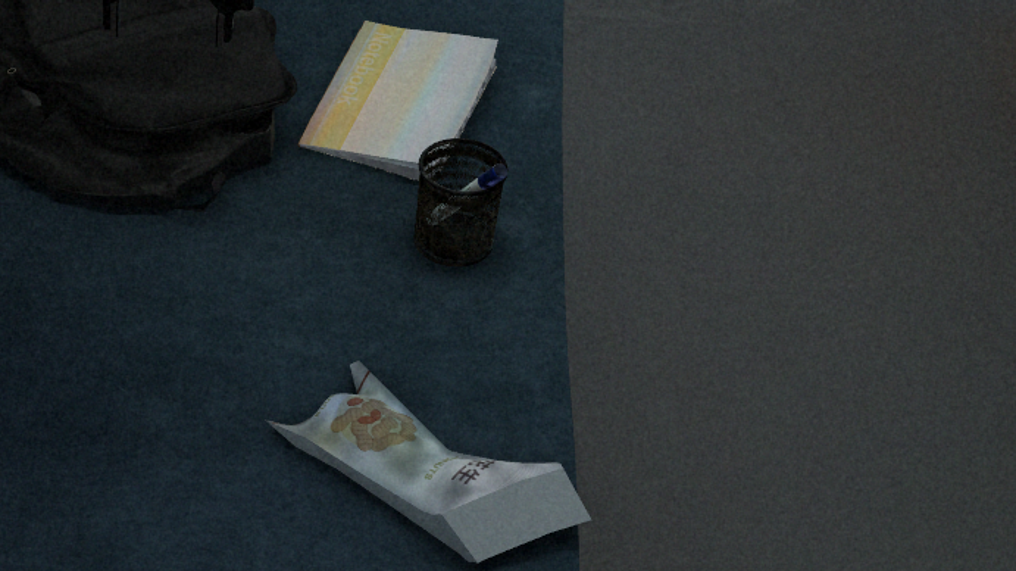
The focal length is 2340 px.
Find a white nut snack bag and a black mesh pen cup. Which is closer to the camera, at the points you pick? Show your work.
White nut snack bag: at (515, 506), depth ≈ 205.0 cm
Black mesh pen cup: at (443, 246), depth ≈ 232.5 cm
Comparison: 205.0 < 232.5
Closer to the camera: white nut snack bag
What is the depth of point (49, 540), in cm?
201.6
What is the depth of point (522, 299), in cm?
231.6
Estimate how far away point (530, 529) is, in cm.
205.3
